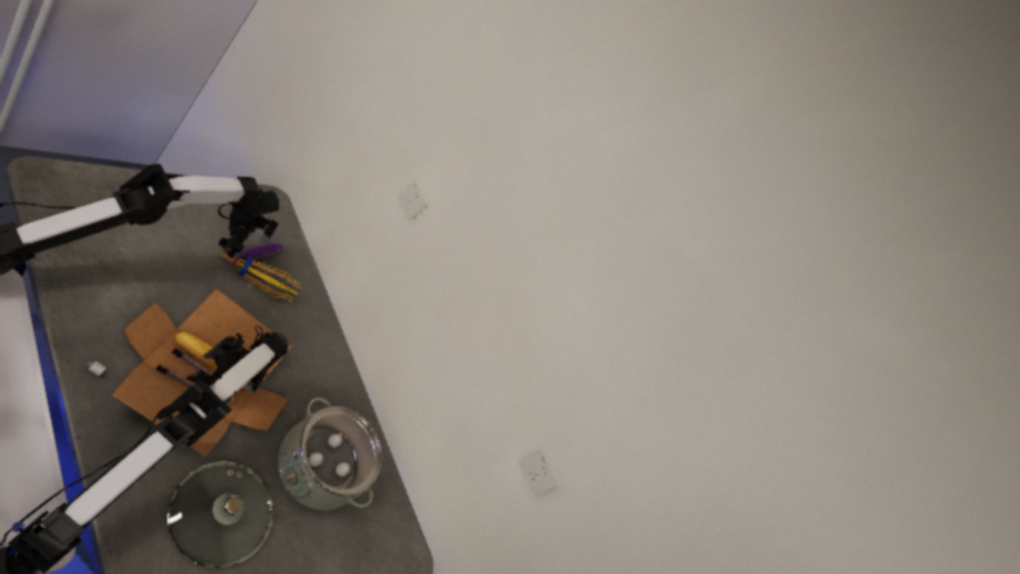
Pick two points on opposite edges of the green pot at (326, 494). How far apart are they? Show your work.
Physical span ≈ 26.4 cm
Endpoints: (314, 508), (347, 408)
Span in pixels = √((347 - 314)² + (508 - 408)²) = 105 px
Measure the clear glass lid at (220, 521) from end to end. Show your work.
Physical span ≈ 23.5 cm
Endpoints: (220, 461), (220, 567)
Span in pixels = 567 - 461 = 106 px
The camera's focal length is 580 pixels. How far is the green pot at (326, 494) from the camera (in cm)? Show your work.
Depth = focal length × physical span / span in pixels = 580 × 26.4 / 105 = 145.8 cm
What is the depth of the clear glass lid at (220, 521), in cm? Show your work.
Depth = focal length × physical span / span in pixels = 580 × 23.5 / 106 = 128.6 cm
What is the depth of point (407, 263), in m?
1.711
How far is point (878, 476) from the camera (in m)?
1.046
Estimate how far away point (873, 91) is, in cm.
103.1
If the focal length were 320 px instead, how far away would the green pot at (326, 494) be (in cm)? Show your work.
Depth = focal length × physical span / span in pixels = 320 × 26.4 / 105 = 80.5 cm
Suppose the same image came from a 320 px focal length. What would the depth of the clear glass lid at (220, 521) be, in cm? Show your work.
Depth = focal length × physical span / span in pixels = 320 × 23.5 / 106 = 70.9 cm
